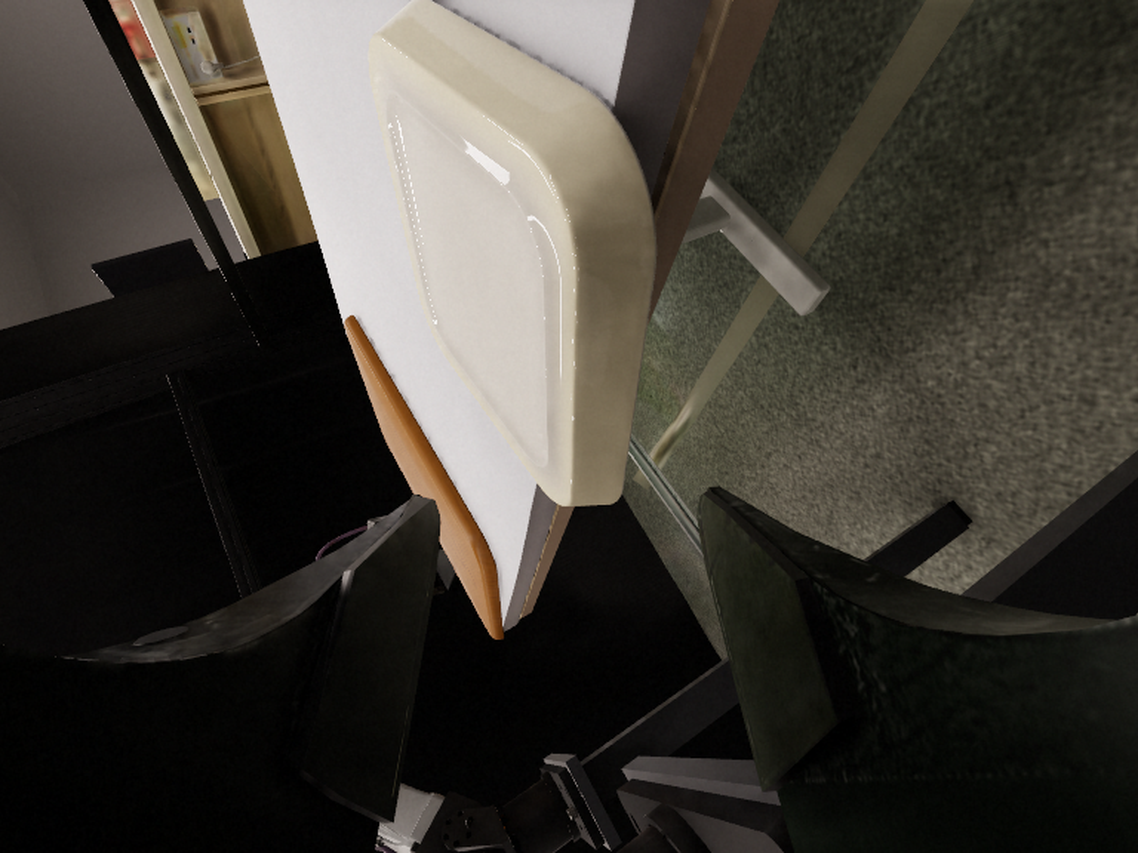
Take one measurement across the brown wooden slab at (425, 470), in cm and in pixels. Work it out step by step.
Actual size ≈ 37.7 cm
Edge pixels: (345, 321), (502, 614)
Size in the image = √((502 − 345)² + (614 − 321)²) = 332 px
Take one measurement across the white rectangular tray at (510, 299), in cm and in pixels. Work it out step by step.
Actual size ≈ 14.6 cm
Edge pixels: (485, 31), (593, 504)
Size in the image = √((593 − 485)² + (504 − 31)²) = 485 px
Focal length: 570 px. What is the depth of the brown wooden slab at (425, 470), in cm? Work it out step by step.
Depth = focal length × actual size ÷ size in the image = 570 × 37.7 ÷ 332 = 64.7 cm
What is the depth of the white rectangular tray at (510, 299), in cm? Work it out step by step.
Depth = focal length × actual size ÷ size in the image = 570 × 14.6 ÷ 485 = 17.2 cm
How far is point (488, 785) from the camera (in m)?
1.402
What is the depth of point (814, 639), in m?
0.081
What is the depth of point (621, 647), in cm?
164.3
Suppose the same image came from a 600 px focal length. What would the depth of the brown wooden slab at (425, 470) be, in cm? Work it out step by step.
Depth = focal length × actual size ÷ size in the image = 600 × 37.7 ÷ 332 = 68.1 cm
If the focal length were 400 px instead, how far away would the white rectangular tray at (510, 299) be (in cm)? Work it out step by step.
Depth = focal length × actual size ÷ size in the image = 400 × 14.6 ÷ 485 = 12.0 cm
